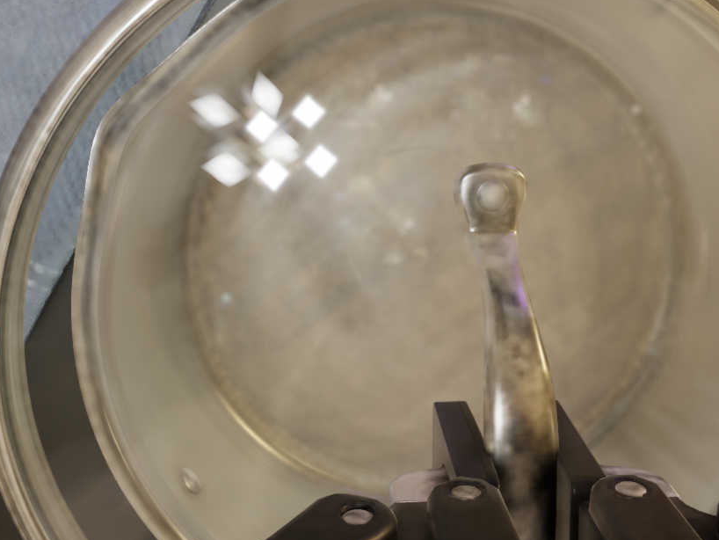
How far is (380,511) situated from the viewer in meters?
0.115

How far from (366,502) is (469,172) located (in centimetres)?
7.5

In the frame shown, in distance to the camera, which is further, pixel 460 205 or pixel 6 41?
pixel 6 41

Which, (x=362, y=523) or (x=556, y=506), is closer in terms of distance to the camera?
(x=362, y=523)

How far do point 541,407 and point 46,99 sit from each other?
0.129 m

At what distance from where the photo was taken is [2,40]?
1.070 feet

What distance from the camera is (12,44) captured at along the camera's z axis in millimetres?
326

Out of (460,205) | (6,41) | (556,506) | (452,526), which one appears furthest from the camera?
(6,41)

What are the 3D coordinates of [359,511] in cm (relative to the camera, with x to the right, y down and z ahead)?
(0.0, 3.6, 11.5)

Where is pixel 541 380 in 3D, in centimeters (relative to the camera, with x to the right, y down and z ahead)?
(3.3, 2.0, 13.9)

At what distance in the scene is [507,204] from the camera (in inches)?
6.40

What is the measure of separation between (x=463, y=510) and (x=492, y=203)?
70 millimetres

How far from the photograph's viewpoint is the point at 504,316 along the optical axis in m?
0.145

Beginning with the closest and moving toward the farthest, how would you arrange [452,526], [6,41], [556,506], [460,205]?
[452,526]
[556,506]
[460,205]
[6,41]

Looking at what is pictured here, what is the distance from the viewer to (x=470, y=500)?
0.387ft

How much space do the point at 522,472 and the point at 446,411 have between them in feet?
0.082

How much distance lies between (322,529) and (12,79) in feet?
0.943

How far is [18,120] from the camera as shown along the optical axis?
13.11 inches

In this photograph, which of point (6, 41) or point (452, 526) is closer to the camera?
point (452, 526)

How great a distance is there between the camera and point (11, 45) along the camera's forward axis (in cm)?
32.7

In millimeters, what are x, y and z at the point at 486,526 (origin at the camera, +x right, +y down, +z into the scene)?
(19, 37, 111)

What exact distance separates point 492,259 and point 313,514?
0.218ft

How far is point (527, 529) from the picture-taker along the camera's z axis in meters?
0.140
